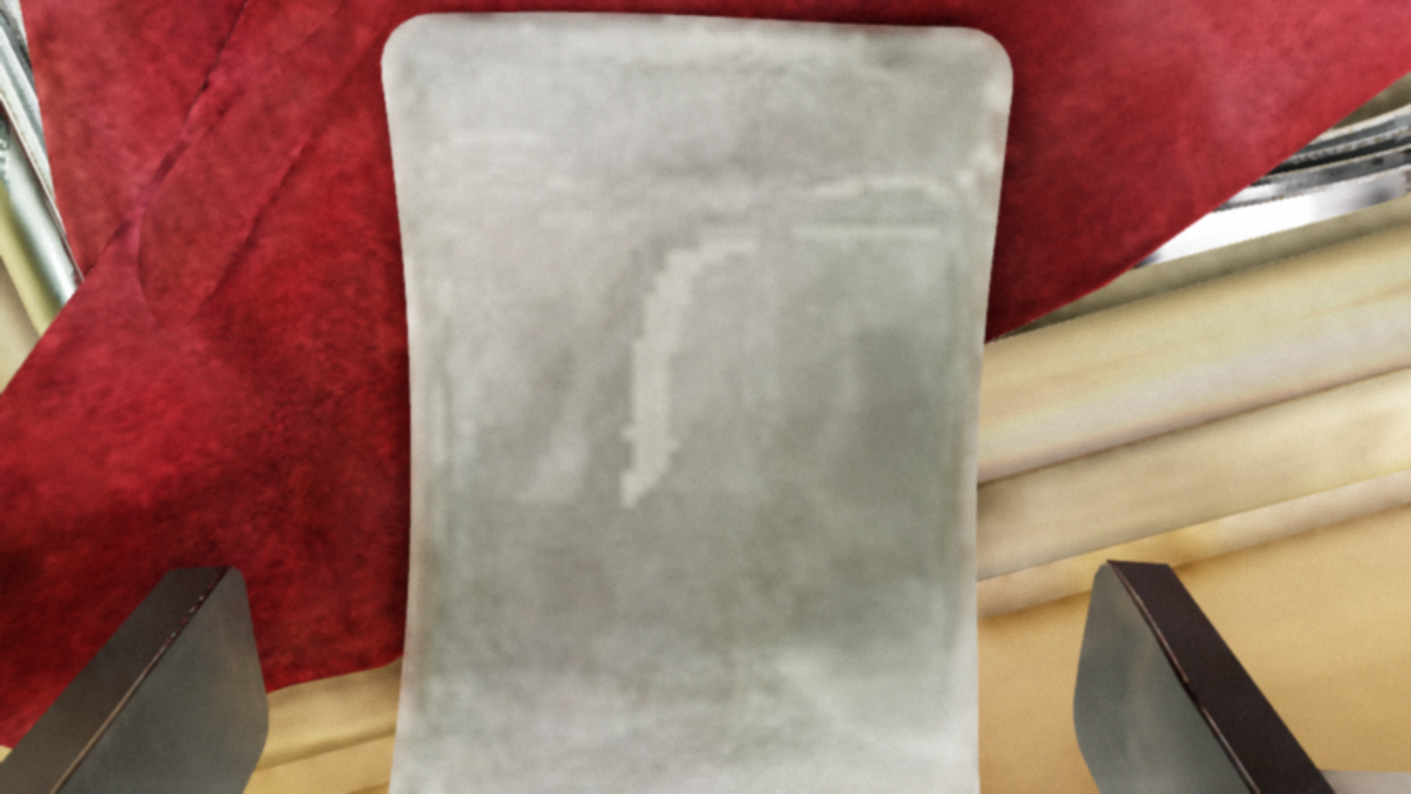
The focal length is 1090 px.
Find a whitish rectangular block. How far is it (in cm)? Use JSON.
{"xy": [725, 370], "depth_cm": 11.8}
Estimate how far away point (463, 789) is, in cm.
12.8
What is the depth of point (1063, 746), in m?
0.178
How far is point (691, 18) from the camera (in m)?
0.118
